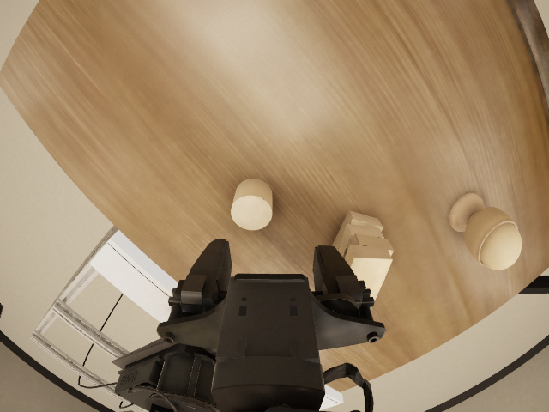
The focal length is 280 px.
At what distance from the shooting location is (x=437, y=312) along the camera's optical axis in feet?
0.980

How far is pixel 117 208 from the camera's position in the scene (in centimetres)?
22.8

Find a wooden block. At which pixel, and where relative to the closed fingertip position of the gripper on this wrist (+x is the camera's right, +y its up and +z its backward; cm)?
[352,220], offset (6.3, 1.8, -4.6)

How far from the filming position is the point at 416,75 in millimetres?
176

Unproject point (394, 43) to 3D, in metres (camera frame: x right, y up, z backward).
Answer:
(0.086, 0.117, -0.166)

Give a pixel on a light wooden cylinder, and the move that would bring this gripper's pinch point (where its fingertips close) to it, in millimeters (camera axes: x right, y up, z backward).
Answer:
(257, 191), offset (-10, 39, -25)

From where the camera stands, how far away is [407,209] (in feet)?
0.750

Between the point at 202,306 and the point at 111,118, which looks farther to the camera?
the point at 111,118

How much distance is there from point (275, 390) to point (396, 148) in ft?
0.641

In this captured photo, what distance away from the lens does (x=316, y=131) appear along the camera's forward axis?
0.199 meters

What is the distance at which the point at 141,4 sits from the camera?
0.495ft

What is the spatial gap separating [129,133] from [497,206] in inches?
13.91

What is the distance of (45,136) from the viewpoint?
194 millimetres

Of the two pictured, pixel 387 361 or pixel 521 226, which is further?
pixel 387 361

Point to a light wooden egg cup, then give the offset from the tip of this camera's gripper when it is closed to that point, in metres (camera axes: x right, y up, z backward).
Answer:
(470, 221), offset (0.167, 0.016, -0.026)

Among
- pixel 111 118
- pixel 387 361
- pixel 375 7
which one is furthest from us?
pixel 387 361

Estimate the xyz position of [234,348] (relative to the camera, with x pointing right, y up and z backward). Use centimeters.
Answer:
(-1.1, -3.9, -7.0)

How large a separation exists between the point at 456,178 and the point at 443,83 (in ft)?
0.280

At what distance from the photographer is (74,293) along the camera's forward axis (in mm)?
336

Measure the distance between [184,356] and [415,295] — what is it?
293 mm
